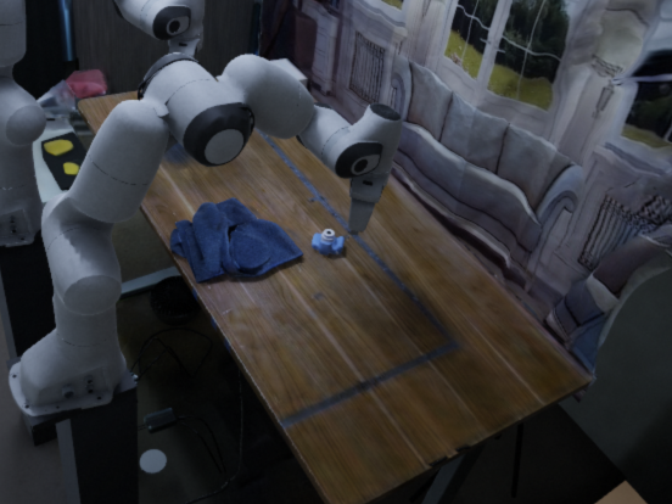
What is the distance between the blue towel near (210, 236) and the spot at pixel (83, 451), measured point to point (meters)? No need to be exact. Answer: 0.6m
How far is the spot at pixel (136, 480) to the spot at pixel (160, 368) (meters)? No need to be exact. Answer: 0.9m
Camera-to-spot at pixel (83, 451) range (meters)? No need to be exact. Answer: 1.5m
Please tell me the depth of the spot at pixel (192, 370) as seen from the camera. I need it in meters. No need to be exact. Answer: 2.6m
